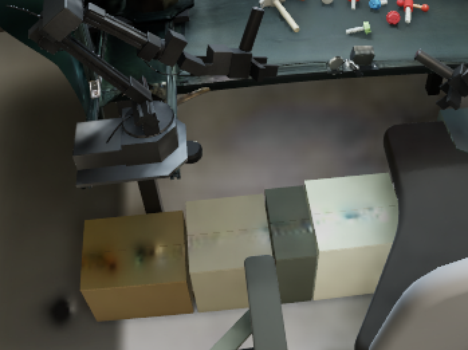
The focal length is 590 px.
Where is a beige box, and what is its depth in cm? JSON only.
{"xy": [209, 228], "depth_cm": 168.6}
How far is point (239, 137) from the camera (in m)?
2.232
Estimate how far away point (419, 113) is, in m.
2.271
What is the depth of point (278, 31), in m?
1.392
